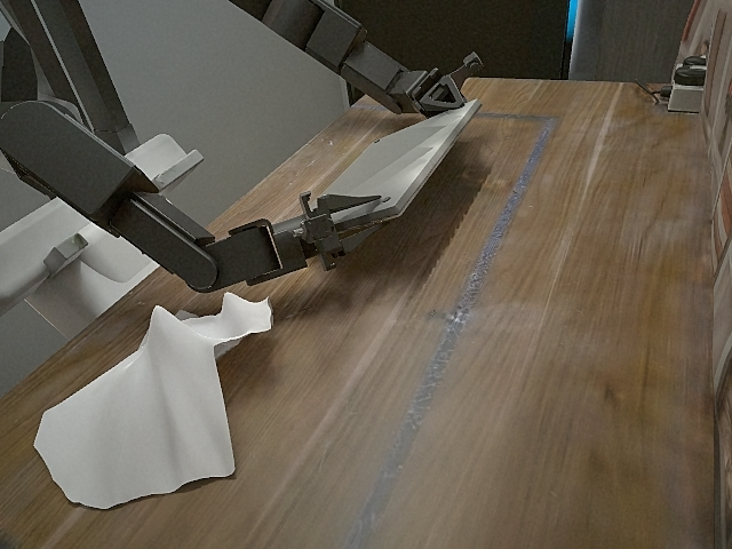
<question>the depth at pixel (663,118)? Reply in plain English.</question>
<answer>1001 mm, roughly.</answer>
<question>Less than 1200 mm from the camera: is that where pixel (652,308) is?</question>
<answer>yes</answer>
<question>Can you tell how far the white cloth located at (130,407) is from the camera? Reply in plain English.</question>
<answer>It's 543 mm away.</answer>
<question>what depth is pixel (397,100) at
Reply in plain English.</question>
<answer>1073 mm or so.</answer>
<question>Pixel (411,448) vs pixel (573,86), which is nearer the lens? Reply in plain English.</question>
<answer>The closer one is pixel (411,448).</answer>
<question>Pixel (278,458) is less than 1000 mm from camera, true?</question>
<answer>yes</answer>
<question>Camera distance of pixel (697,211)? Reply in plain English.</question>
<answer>It's 759 mm away.</answer>
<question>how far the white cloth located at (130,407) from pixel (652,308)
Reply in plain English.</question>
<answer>589 mm or so.</answer>
